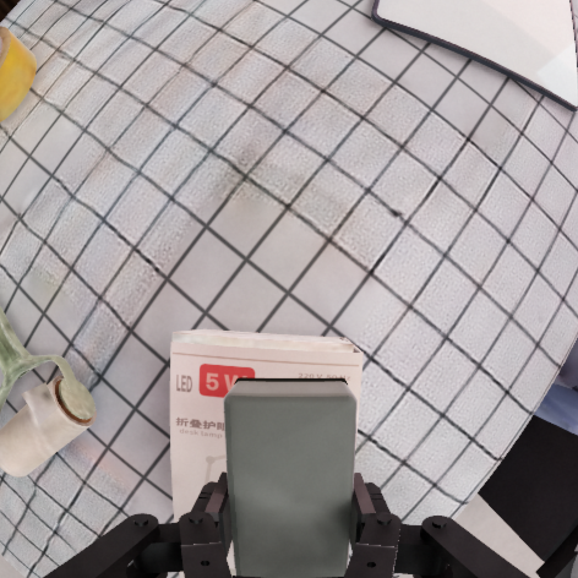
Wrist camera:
The displacement from the fingertips to the lint roller seen at (67, 398) in the end-effector frame is 16.0cm left, 1.5cm up and 7.7cm forward.
